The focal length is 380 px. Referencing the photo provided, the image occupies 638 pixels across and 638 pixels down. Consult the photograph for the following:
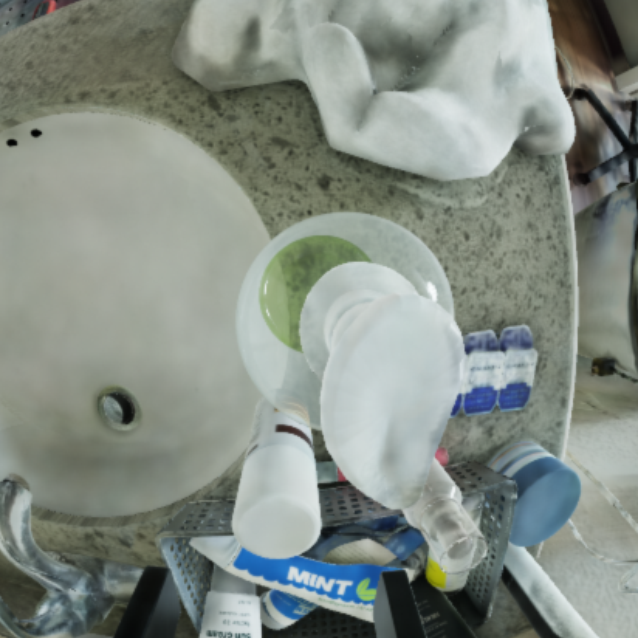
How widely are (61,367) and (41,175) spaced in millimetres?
221

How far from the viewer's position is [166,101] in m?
0.21

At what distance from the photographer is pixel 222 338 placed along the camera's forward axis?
34.3 centimetres

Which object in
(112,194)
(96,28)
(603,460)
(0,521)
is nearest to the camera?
(0,521)

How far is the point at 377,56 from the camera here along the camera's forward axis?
0.17m

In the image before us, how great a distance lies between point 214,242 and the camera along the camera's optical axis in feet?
0.97

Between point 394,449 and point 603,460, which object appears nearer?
point 394,449

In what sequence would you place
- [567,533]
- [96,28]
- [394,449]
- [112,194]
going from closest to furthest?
[394,449], [96,28], [112,194], [567,533]

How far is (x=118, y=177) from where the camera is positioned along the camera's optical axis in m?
0.29

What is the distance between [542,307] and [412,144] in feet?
0.52

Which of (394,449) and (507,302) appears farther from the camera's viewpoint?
(507,302)

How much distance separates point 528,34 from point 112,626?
569 mm

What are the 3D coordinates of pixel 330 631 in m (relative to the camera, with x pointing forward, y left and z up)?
(0.241, -0.015, -0.256)

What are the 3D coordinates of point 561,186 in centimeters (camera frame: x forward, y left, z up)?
(23.9, -18.6, 9.9)

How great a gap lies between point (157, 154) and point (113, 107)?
0.06m

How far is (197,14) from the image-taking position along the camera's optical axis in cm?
18.2

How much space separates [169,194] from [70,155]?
0.345 feet

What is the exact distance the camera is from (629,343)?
1.910 feet

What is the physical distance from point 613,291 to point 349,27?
28.91 inches

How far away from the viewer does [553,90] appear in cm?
18.4

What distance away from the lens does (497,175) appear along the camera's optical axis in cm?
23.4

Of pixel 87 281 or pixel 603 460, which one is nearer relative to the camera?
pixel 87 281

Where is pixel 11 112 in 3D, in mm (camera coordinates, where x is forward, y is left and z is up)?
(197, 236, 163)
